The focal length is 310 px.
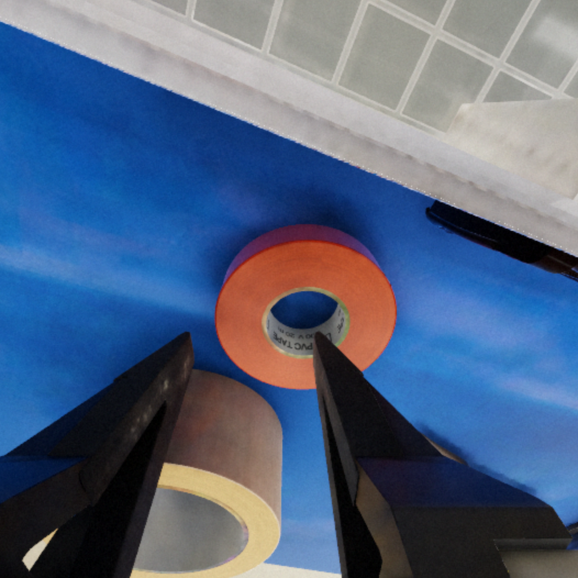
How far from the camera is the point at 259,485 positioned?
0.456ft

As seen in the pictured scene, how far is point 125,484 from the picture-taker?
0.09 m

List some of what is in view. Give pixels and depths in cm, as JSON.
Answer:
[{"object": "red tape roll", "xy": [247, 286], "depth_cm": 11.9}]

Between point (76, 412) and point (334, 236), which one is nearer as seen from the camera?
point (76, 412)

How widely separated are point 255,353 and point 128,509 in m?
0.07

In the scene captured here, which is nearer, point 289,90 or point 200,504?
point 289,90

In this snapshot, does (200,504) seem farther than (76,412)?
Yes

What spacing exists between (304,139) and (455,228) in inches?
2.80

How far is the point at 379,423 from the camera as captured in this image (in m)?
0.07

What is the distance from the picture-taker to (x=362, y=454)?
0.07 m

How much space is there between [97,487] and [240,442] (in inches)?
3.21

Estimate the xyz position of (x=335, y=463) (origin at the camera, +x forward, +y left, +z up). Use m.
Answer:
(0.091, -0.013, -0.049)

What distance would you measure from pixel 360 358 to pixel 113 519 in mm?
99

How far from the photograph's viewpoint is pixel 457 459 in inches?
7.78

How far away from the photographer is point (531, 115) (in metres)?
0.07

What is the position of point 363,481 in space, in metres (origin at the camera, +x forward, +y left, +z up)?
(0.061, -0.014, -0.036)

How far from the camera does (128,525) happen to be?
82 millimetres

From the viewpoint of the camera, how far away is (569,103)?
0.06 meters
